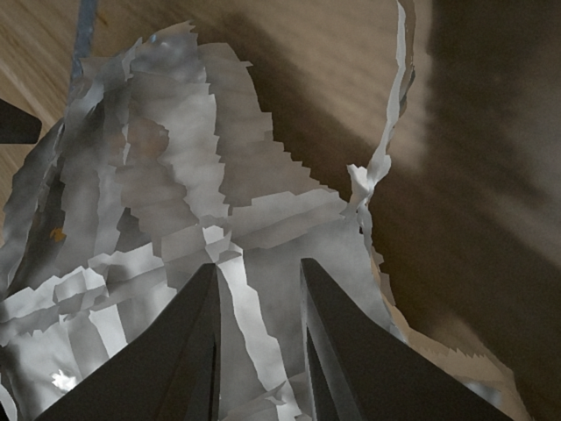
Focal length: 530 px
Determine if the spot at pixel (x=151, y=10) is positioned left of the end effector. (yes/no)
yes

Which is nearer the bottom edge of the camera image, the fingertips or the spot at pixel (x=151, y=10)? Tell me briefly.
The fingertips are closer to the bottom edge than the spot at pixel (x=151, y=10).

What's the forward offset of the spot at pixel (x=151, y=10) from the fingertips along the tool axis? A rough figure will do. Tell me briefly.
Still 7 inches.

